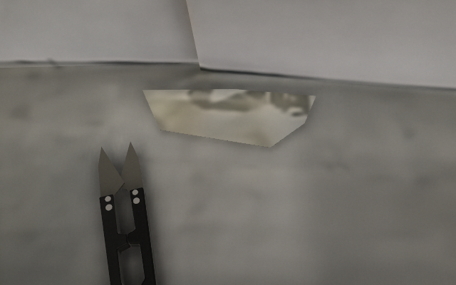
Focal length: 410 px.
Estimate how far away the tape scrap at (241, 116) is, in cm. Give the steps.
Real size ≈ 10.0 cm
Edge pixels: (151, 109), (304, 122)
Apparent size = √((304 − 151)² + (122 − 109)²) = 154 px
Distance = focal length × real size ÷ apparent size = 410 × 10.0 ÷ 154 = 26.6 cm
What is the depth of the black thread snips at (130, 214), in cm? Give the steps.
Real size ≈ 2.5 cm
Edge pixels: (101, 219), (148, 212)
Apparent size = √((148 − 101)² + (219 − 212)²) = 48 px
Distance = focal length × real size ÷ apparent size = 410 × 2.5 ÷ 48 = 21.4 cm
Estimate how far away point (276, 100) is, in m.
0.267
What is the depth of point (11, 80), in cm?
28.6
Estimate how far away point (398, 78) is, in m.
0.262
